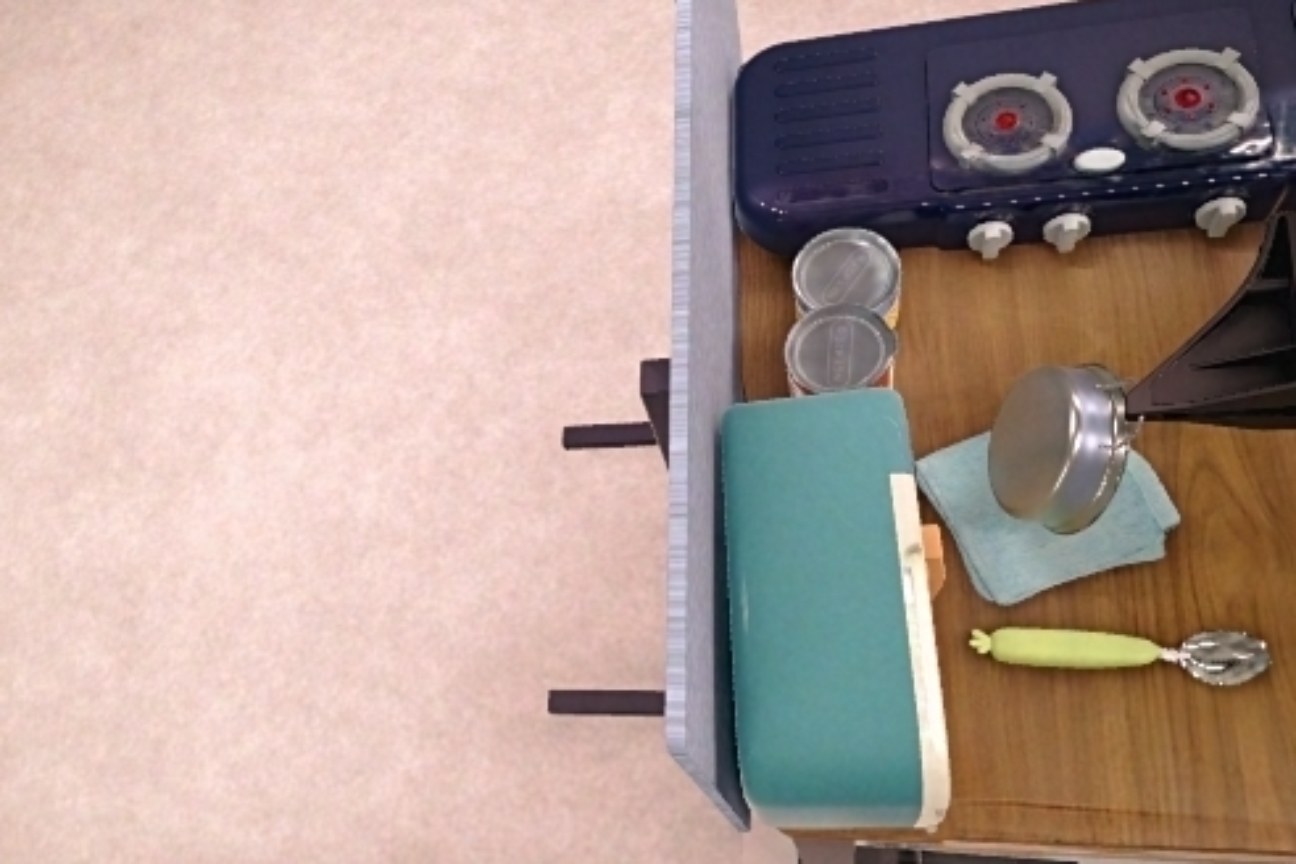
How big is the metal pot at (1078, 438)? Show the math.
Physical span ~ 9.5 cm
Edge pixels: (1030, 521), (1090, 363)
Apparent span = sqrt((1090 - 1030)**2 + (521 - 363)**2) = 169 px
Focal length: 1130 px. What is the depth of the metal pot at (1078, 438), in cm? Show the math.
Depth = focal length * physical span / apparent span = 1130 * 9.5 / 169 = 63.5 cm
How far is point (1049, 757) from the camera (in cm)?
65.8
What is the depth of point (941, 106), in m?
0.787
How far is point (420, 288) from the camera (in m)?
1.755
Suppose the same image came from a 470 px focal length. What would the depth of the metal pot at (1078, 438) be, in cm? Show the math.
Depth = focal length * physical span / apparent span = 470 * 9.5 / 169 = 26.4 cm
